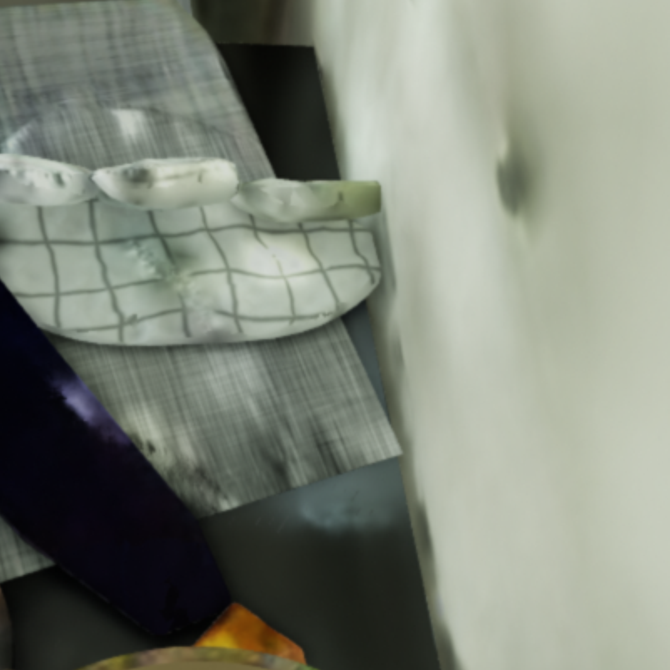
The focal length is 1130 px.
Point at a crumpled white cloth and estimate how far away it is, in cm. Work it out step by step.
Location: (76, 248)
Edge pixels: (141, 345), (146, 158)
Apparent size = √((146 − 141)² + (345 − 158)²) = 187 px
Physical size ≈ 12.7 cm
Depth = focal length × physical size ÷ apparent size = 1130 × 12.7 ÷ 187 = 76.7 cm
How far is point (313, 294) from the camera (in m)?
0.827
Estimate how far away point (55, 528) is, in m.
0.689
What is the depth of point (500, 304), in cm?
62.8
